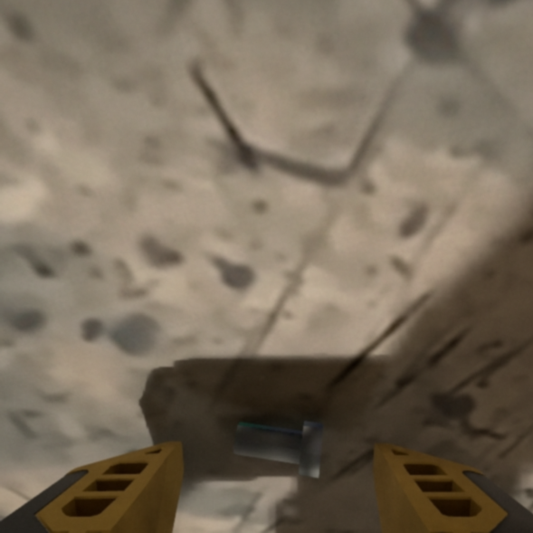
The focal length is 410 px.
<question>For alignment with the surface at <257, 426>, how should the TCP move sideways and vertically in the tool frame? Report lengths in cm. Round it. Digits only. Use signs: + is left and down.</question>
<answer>+1, -1</answer>
